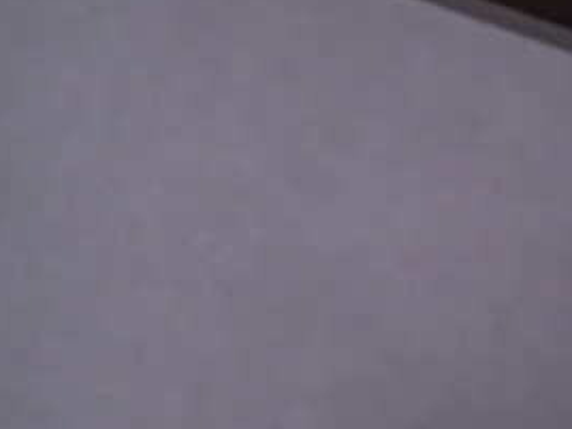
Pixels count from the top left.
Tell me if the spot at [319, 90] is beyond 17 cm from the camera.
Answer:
no
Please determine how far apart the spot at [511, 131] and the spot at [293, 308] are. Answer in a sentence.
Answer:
As the crow flies, the spot at [511, 131] to the spot at [293, 308] is 2.1 cm.
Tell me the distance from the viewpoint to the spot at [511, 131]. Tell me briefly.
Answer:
The spot at [511, 131] is at a depth of 11.6 cm.
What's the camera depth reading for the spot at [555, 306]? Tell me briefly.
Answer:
The camera depth at the spot at [555, 306] is 11.7 cm.
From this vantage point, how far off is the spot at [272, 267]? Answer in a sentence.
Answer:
The camera sees the spot at [272, 267] at a depth of 12.2 cm.
